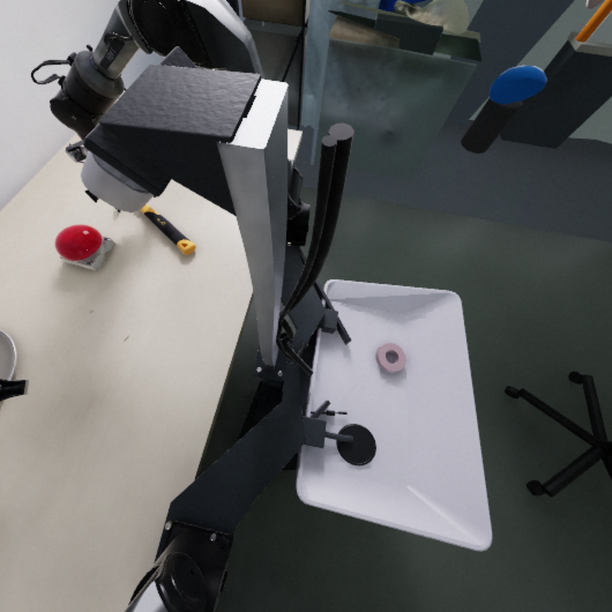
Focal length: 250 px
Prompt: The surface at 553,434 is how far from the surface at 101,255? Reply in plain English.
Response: Approximately 189.4 centimeters.

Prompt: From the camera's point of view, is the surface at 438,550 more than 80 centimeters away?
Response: yes

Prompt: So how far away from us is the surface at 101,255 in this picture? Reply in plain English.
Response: The camera is 54.6 centimeters from the surface at 101,255.

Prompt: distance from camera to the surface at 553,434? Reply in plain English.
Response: It's 126.9 centimeters away.

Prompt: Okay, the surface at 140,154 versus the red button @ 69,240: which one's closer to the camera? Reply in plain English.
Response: That's the surface at 140,154.

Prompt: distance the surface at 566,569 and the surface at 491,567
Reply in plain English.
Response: About 29.0 centimeters.

